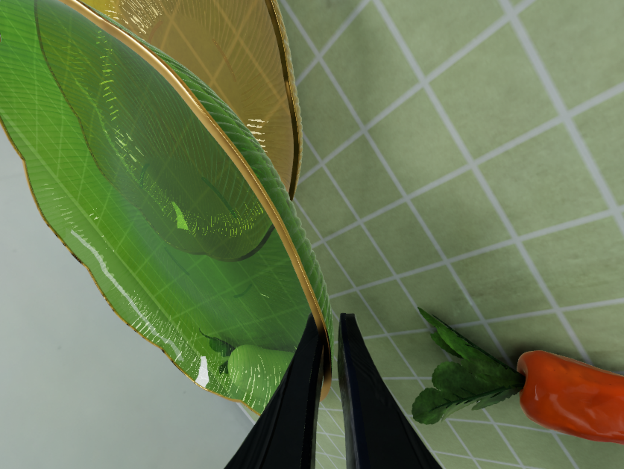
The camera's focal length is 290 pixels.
(1) How much more remote from the camera is the green plate at (191, 242) than the orange carrot at (546, 379)?
A: 2 inches B: 1 inch
Solution: A
(2) I want to know how far the spot at (455, 134) is from the camera. Use inches.
Solution: 6 inches
(3) I need to know which is nearer the camera, the spot at (484, 390) or the spot at (93, 454).
A: the spot at (93, 454) B: the spot at (484, 390)
Solution: B
(4) I'd like the distance from the camera to the spot at (539, 322).
A: 1 inch B: 6 inches C: 3 inches D: 2 inches
Solution: B
(5) Could you estimate how far the spot at (347, 80) is from the camera?
A: 6 inches B: 3 inches
Solution: A
(6) From where this photo was taken, how far away is the spot at (73, 459)?
A: 10 inches B: 15 inches
Solution: B
(7) From where this photo was taken, how far away is the spot at (1, 246)?
A: 17 inches B: 37 inches
Solution: A
(8) What distance separates the spot at (455, 134) from the spot at (484, 390)?
A: 3 inches B: 6 inches C: 12 inches
Solution: B
